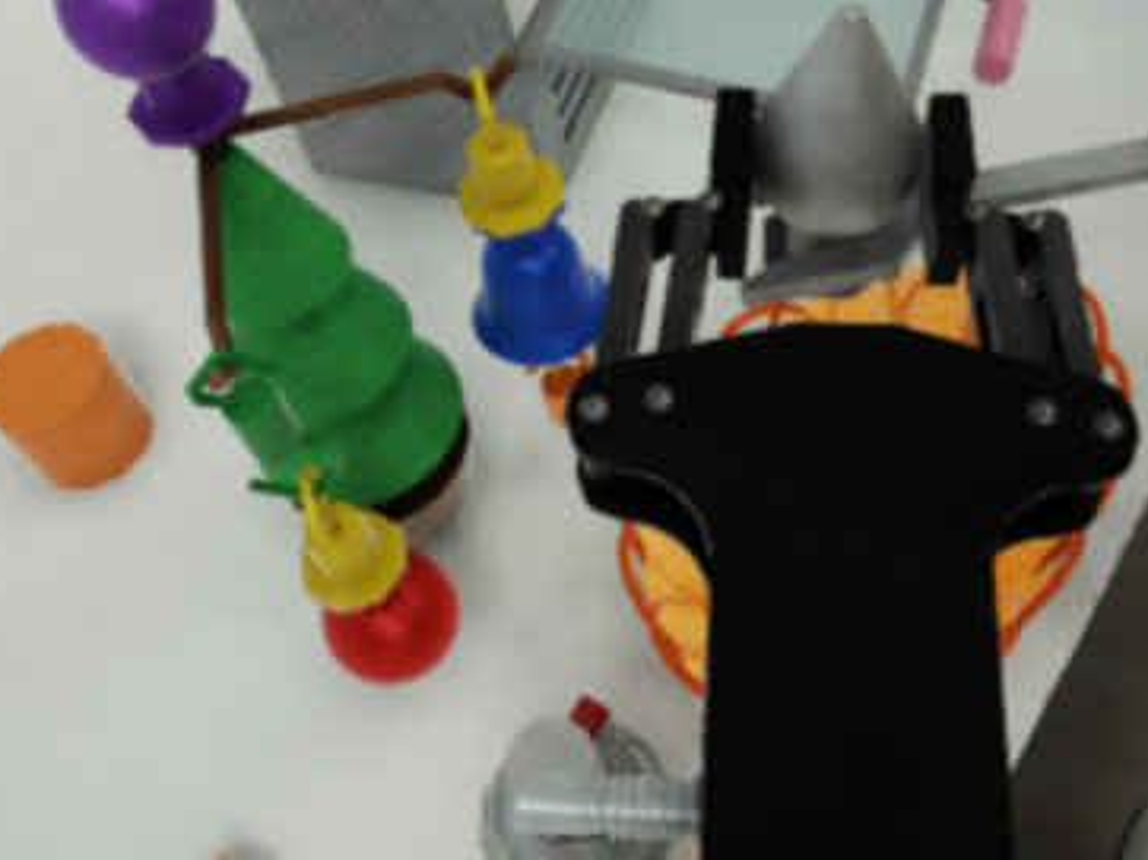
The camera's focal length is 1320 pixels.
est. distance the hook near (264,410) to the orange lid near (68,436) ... 7 in
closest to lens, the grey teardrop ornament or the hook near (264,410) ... The grey teardrop ornament
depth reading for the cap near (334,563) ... 13 in
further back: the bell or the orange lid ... The orange lid
